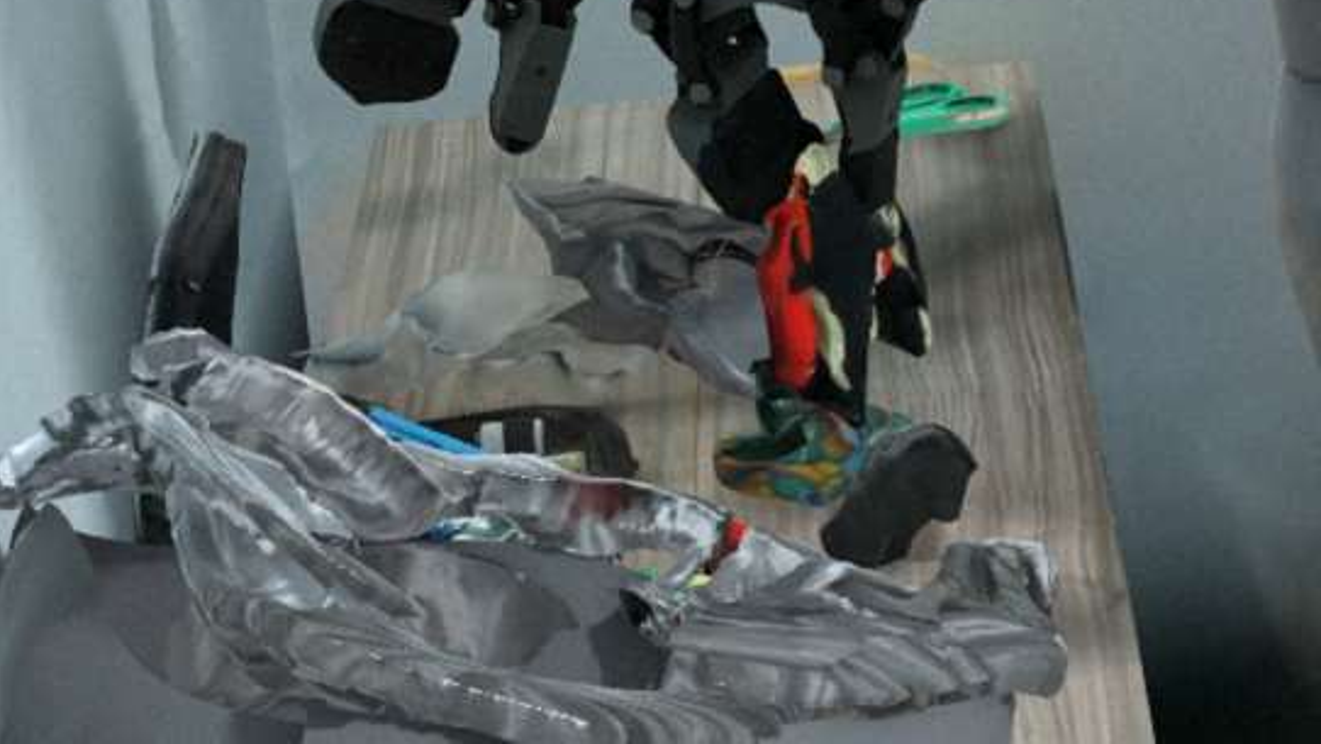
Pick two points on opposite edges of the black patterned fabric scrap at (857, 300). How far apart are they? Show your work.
Physical span ≈ 6.3 cm
Edges: (766, 246), (931, 345)
Span in the image = √((931 − 766)² + (345 − 246)²) = 192 px
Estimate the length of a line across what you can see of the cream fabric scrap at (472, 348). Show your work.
Physical span ≈ 5.2 cm
Edges: (472, 268), (472, 406)
Span in the image = 406 − 268 = 138 px
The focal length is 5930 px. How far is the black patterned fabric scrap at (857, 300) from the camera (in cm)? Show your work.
Distance = focal length × physical span ÷ span in the image = 5930 × 6.3 ÷ 192 = 194.6 cm
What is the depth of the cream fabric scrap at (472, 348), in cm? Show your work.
Distance = focal length × physical span ÷ span in the image = 5930 × 5.2 ÷ 138 = 223.4 cm
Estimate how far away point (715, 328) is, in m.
2.259
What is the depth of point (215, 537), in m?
1.613
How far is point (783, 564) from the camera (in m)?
1.825
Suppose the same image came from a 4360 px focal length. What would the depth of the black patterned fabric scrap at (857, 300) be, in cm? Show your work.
Distance = focal length × physical span ÷ span in the image = 4360 × 6.3 ÷ 192 = 143.1 cm
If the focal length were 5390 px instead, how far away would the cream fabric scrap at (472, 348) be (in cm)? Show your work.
Distance = focal length × physical span ÷ span in the image = 5390 × 5.2 ÷ 138 = 203.1 cm
